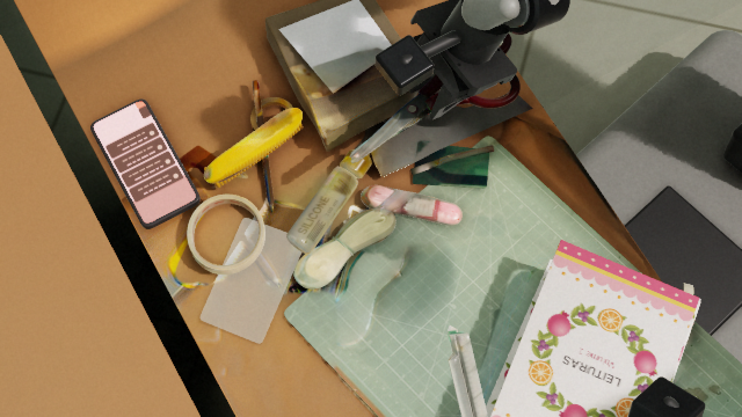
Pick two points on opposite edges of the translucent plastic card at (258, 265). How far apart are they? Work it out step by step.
Actual size: about 12.4 cm
Edge pixels: (229, 332), (275, 228)
Size in the image = sqrt((275 - 229)^2 + (332 - 228)^2) = 114 px
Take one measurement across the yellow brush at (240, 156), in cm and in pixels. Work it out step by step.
Actual size: about 12.8 cm
Edge pixels: (207, 181), (302, 113)
Size in the image = sqrt((302 - 207)^2 + (181 - 113)^2) = 117 px
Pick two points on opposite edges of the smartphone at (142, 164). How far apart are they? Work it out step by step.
Actual size: about 6.9 cm
Edge pixels: (117, 178), (173, 148)
Size in the image = sqrt((173 - 117)^2 + (178 - 148)^2) = 64 px
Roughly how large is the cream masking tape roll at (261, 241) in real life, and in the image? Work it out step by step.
Actual size: about 9.0 cm
Edge pixels: (226, 194), (226, 274)
Size in the image = 274 - 194 = 80 px
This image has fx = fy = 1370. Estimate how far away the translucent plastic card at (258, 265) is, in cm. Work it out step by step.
Distance from the camera = focal length * actual size / size in the image = 1370 * 12.4 / 114 = 149.0 cm
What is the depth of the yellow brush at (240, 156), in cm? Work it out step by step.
Distance from the camera = focal length * actual size / size in the image = 1370 * 12.8 / 117 = 149.9 cm
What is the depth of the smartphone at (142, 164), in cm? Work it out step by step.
Distance from the camera = focal length * actual size / size in the image = 1370 * 6.9 / 64 = 147.7 cm
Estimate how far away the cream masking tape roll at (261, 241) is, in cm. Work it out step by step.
Distance from the camera = focal length * actual size / size in the image = 1370 * 9.0 / 80 = 154.1 cm
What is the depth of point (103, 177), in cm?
230.0
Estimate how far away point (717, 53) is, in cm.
212.0
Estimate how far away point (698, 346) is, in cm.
139.9
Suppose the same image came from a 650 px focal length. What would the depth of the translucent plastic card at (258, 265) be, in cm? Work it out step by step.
Distance from the camera = focal length * actual size / size in the image = 650 * 12.4 / 114 = 70.7 cm
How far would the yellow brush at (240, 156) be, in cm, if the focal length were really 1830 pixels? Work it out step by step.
Distance from the camera = focal length * actual size / size in the image = 1830 * 12.8 / 117 = 200.2 cm
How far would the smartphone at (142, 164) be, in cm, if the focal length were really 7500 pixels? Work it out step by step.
Distance from the camera = focal length * actual size / size in the image = 7500 * 6.9 / 64 = 808.6 cm
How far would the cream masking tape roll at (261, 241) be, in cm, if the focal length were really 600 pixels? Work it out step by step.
Distance from the camera = focal length * actual size / size in the image = 600 * 9.0 / 80 = 67.5 cm
